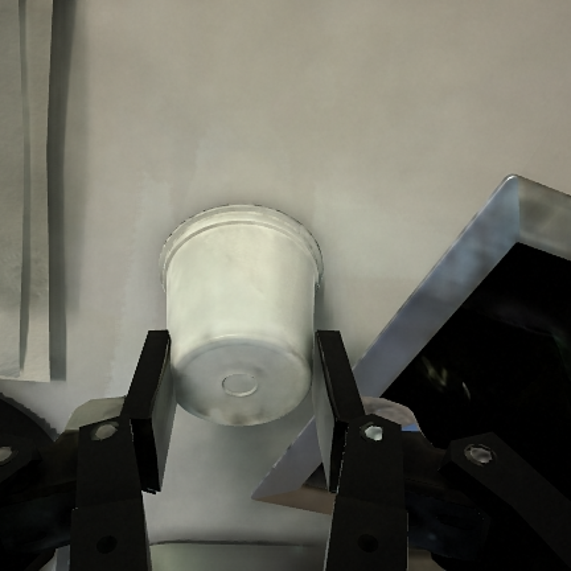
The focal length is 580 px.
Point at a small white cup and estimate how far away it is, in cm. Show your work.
Position in the image: (261, 266)
Edge pixels: (241, 205), (241, 425)
Span in pixels = 425 − 205 = 220 px
True span ≈ 6.1 cm
Depth = focal length × true span / span in pixels = 580 × 6.1 / 220 = 16.1 cm
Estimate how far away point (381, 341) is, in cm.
19.9
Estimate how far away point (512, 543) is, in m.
0.108
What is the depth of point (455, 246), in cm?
17.2
